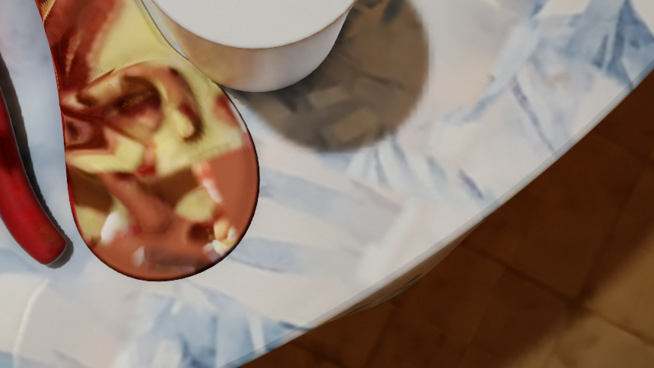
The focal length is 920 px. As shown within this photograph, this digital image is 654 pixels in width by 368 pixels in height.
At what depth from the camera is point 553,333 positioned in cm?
115.2

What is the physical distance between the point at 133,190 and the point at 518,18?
0.559 feet

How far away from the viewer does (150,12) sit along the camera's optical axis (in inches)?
14.49

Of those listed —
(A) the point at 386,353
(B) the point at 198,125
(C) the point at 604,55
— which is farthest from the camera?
(A) the point at 386,353

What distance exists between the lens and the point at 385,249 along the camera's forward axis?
1.223ft

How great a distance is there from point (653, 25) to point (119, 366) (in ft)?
0.846

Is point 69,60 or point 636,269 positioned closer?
point 69,60

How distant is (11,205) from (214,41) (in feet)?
0.440

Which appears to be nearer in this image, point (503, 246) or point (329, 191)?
point (329, 191)

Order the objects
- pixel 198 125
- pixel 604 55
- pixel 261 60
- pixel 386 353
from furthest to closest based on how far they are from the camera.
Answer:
1. pixel 386 353
2. pixel 604 55
3. pixel 198 125
4. pixel 261 60

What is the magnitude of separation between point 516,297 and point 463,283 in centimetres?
6.9

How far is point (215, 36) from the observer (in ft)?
0.844

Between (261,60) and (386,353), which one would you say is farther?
(386,353)

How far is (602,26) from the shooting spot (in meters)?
0.381

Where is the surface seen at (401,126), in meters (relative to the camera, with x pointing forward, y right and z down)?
(0.374, 0.030, -0.023)

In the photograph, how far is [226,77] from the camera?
33.8 centimetres

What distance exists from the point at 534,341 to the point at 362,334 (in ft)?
0.703

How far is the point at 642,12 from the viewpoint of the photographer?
1.256 ft

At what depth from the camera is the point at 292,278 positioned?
0.370 meters

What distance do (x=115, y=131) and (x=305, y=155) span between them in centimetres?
7.6

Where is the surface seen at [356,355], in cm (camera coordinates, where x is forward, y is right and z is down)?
(113.4, 3.6, 21.0)

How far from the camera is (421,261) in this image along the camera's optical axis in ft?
1.230

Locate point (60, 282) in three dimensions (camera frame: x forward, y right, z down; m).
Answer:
(0.363, -0.105, 0.039)
